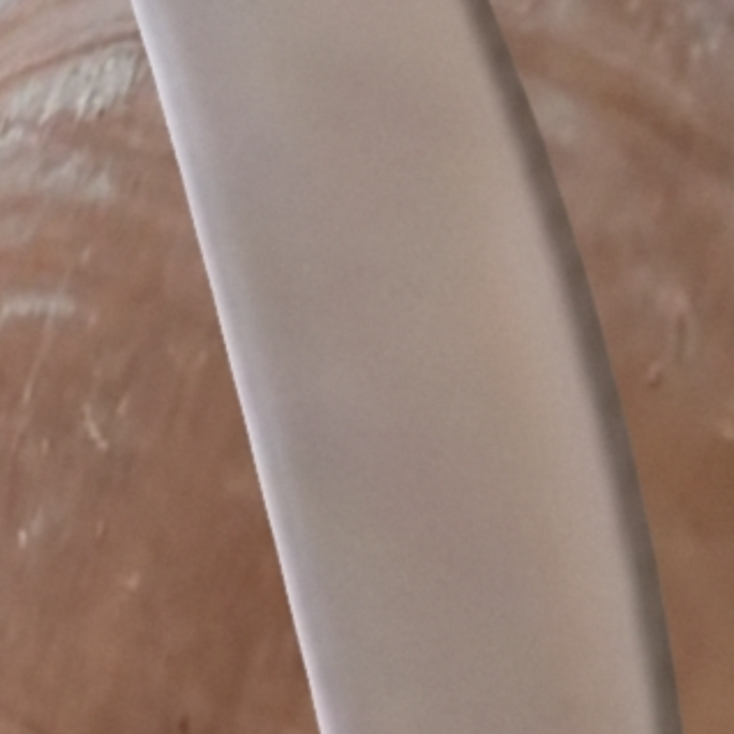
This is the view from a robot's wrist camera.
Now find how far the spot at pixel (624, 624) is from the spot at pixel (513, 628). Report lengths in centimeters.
1.0
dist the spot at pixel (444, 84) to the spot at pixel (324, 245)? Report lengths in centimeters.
1.9
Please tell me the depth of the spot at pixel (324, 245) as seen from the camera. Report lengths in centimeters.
8.2
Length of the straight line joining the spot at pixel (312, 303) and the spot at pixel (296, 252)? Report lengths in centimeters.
0.5
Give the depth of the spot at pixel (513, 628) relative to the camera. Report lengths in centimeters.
7.6
